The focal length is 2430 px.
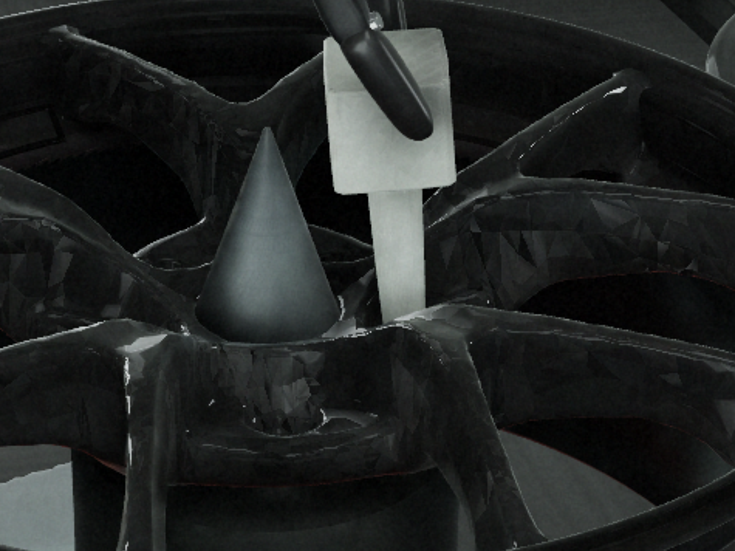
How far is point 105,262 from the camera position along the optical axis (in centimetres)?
89.8

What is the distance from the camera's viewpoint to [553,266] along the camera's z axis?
92.2 cm

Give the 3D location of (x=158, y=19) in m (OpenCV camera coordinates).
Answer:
(-0.092, -0.113, 1.066)

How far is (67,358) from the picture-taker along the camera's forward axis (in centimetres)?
80.5

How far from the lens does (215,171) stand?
0.96 m

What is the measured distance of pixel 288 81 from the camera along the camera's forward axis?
98.9 centimetres

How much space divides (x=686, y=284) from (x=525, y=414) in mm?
179

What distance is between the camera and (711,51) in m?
1.54

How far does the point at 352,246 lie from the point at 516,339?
156 mm

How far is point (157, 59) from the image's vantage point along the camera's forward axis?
1066 millimetres

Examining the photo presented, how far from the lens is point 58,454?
8.563ft

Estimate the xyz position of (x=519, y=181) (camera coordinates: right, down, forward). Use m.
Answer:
(0.057, -0.035, 0.919)

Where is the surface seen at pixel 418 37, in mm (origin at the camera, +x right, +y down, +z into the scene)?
(18, -82, 838)

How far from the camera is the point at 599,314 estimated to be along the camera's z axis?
1.06m

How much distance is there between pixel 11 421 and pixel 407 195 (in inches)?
6.25
